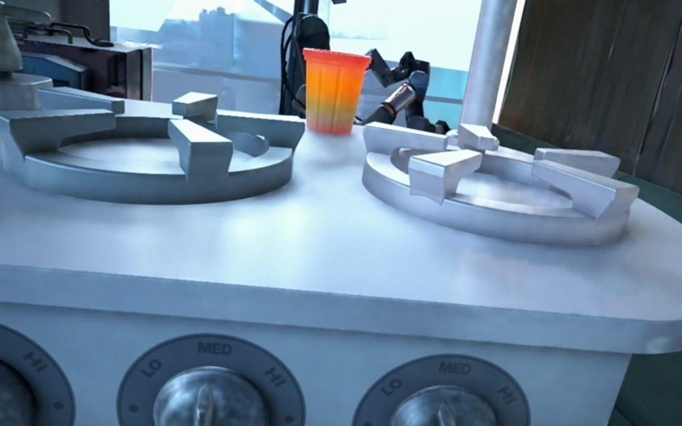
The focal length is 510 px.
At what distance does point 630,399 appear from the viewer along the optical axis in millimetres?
1451

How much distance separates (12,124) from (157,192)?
5.9cm

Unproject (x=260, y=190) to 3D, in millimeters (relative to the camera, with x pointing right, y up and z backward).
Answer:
(-35, 10, -225)

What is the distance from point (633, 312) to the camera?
0.16 meters

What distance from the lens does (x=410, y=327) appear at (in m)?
0.15

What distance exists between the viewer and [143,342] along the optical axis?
0.16m

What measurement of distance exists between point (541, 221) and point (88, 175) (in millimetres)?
176

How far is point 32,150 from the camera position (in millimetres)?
202

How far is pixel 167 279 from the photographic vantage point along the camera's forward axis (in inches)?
5.72

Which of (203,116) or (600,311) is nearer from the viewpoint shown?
(600,311)

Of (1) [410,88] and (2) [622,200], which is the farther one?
(1) [410,88]

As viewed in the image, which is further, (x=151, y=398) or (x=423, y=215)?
(x=423, y=215)

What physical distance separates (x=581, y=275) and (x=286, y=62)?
152.1 cm

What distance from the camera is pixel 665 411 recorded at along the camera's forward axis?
54.94 inches

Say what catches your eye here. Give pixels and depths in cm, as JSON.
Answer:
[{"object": "orange cup", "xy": [331, 107], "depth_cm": 37.3}]

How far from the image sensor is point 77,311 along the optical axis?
152 mm

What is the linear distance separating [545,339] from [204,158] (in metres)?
0.14

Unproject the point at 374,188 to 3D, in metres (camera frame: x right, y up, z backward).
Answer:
(0.016, 0.012, -0.245)
